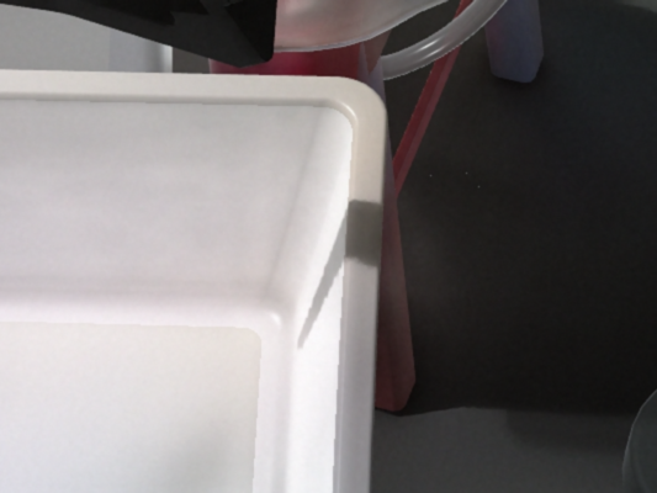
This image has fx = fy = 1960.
- viewer distance to the spot at pixel (397, 356): 109.3 centimetres
- camera-to-spot at pixel (37, 223) distance: 51.2 centimetres
- farther of the spot at pixel (211, 31) and the spot at pixel (130, 387): The spot at pixel (130, 387)
- closest to lens, the spot at pixel (350, 65) or the spot at pixel (83, 194): The spot at pixel (83, 194)
